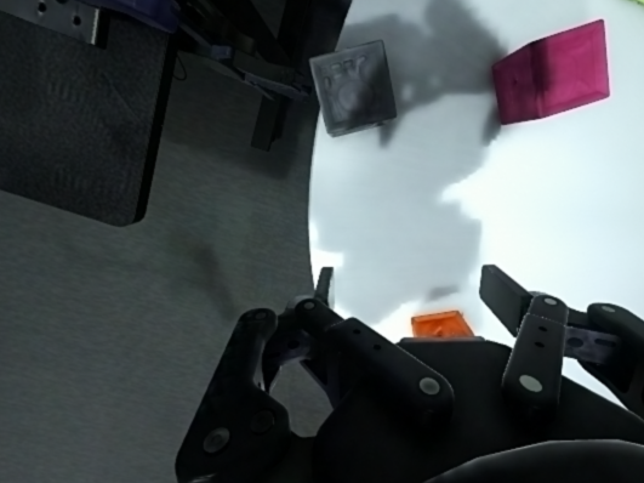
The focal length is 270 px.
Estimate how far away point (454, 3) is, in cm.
23.2
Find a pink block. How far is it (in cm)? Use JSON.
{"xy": [563, 72], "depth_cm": 19.8}
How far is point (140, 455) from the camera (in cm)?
131.5
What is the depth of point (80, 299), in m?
1.11
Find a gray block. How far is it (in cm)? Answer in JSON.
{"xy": [359, 104], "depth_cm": 20.1}
